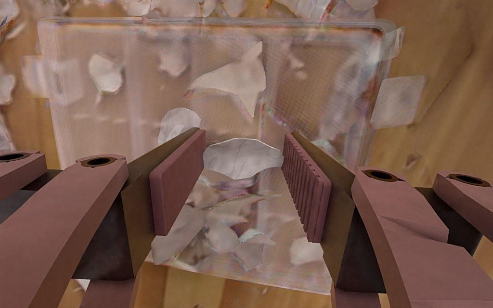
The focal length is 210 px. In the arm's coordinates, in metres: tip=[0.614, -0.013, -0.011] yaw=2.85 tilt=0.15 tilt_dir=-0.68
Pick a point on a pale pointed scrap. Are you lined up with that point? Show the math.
Pale pointed scrap: at (240, 74)
Going straight down, the gripper lands at: (247, 144)
Error right in the image ≈ -0.005 m
Error up in the image ≈ 0.038 m
Image right, in the arm's axes = (cos(yaw), sin(yaw)) = (cos(2.85), sin(2.85)) = (-0.958, 0.287)
Image up, in the arm's axes = (-sin(yaw), cos(yaw)) = (-0.287, -0.958)
Move = error right * image right + error up * image up = -0.005 * (-0.958, 0.287) + 0.038 * (-0.287, -0.958) = (-0.006, -0.038) m
New position = tip + move = (0.614, -0.013) + (-0.006, -0.038) = (0.608, -0.051) m
Length of the move = sqrt((-0.006)^2 + (-0.038)^2) = 0.038 m
Lined up (within 0.02 m)? 0.038 >= 0.02, so no
